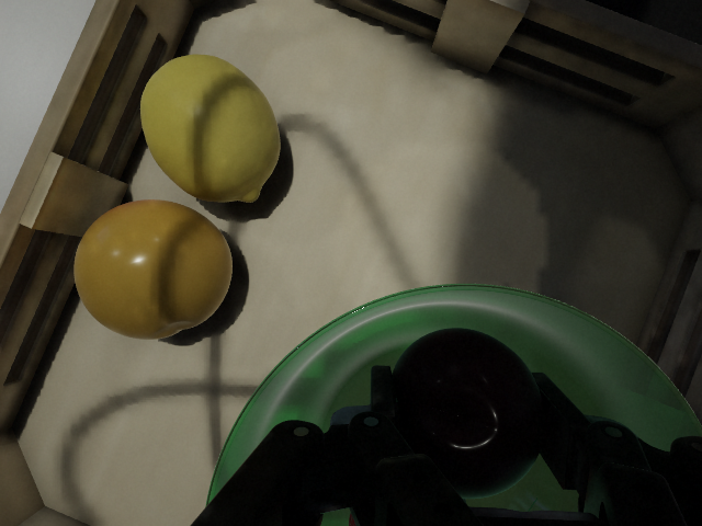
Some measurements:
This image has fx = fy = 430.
The image puts the yellow lemon at pixel column 190, row 132 at a depth of 161 mm.
From the surface at column 411, row 387 to the yellow-orange fruit at pixel column 153, row 267 it is 102 mm.
The surface at column 442, row 175 is at a depth of 211 mm.
Comparing the surface at column 411, row 387 and the surface at column 588, row 249, the more distant object is the surface at column 588, row 249.
The distance between the lens and the yellow-orange fruit at pixel column 153, row 267 is 158 mm.
The depth of the surface at column 249, row 24 is 216 mm.
